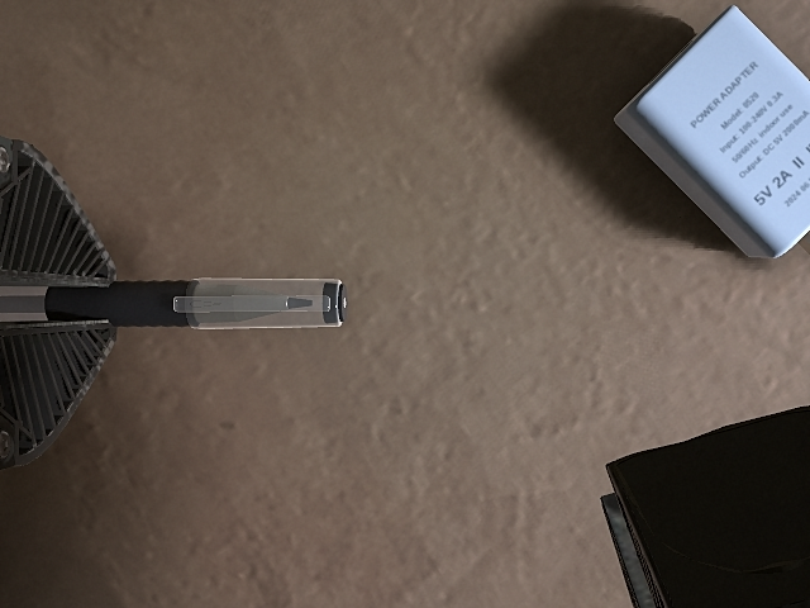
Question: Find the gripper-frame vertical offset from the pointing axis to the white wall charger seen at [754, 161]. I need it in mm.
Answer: Up by 31 millimetres

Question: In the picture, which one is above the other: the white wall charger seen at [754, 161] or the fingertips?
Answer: The white wall charger seen at [754, 161]

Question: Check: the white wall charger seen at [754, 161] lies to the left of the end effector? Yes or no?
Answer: No

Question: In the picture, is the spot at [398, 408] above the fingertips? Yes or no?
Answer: No

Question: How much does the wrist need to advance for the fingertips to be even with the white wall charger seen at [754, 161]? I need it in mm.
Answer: 16 millimetres

